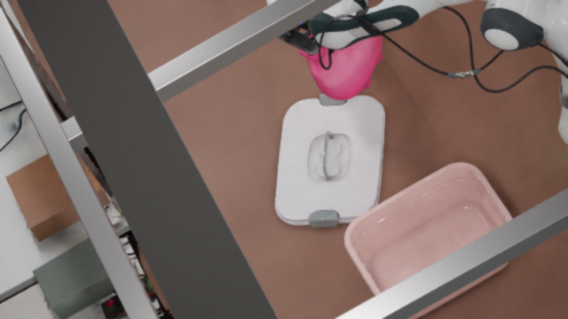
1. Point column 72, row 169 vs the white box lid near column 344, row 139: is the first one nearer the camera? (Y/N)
Y.
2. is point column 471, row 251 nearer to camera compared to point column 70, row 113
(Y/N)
Y.
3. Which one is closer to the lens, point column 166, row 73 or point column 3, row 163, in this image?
Point column 166, row 73.
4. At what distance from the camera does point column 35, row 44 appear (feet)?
16.1 ft.
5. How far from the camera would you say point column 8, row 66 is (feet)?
11.1 ft.
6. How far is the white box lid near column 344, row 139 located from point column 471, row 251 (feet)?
5.2 ft.
